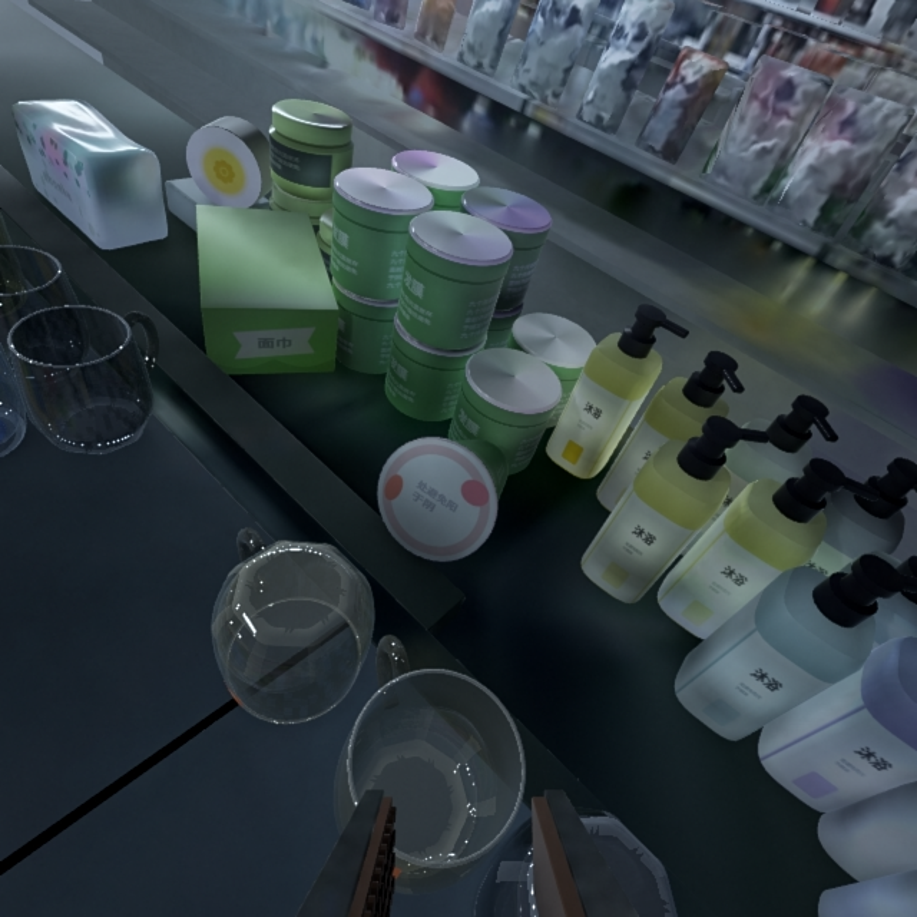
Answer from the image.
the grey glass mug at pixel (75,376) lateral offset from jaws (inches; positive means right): -10
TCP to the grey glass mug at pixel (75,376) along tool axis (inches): 9
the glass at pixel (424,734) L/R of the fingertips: left
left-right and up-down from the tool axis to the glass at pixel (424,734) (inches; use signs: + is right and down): (-1, 2)
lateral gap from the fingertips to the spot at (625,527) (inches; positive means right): 5
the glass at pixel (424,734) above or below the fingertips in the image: above
